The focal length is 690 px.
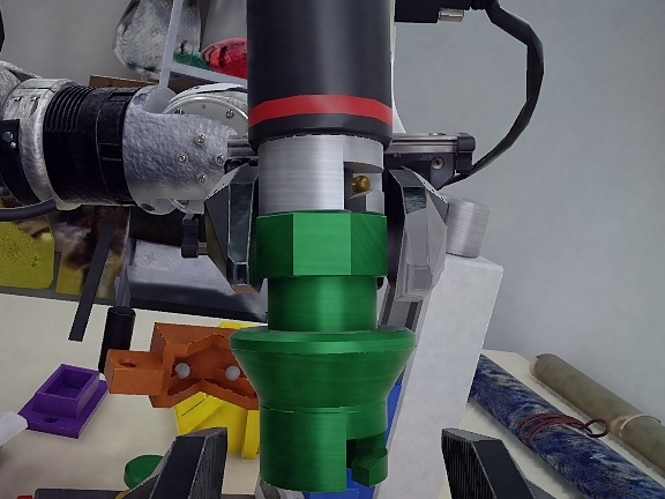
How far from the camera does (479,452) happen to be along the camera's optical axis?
0.130 m

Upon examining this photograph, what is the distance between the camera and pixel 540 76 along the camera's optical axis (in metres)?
0.253

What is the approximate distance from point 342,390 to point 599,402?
0.785m

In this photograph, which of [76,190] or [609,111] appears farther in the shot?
[609,111]

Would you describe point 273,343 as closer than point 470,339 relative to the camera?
Yes

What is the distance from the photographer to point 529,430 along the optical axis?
70.8cm

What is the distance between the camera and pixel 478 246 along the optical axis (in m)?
0.330

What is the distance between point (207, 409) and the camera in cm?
54.3

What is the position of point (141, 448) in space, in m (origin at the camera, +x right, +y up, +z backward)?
(-0.153, -0.160, -0.548)

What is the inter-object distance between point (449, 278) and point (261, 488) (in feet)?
0.757

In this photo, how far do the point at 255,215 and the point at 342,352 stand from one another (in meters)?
0.046

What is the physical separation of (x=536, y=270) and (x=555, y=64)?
34.3cm

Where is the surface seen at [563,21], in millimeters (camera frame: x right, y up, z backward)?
(380, 374, -1137)

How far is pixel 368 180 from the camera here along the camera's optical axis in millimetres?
164

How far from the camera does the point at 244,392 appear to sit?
369mm

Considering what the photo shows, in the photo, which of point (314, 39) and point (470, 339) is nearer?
point (314, 39)

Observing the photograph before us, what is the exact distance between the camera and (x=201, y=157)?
0.994 ft
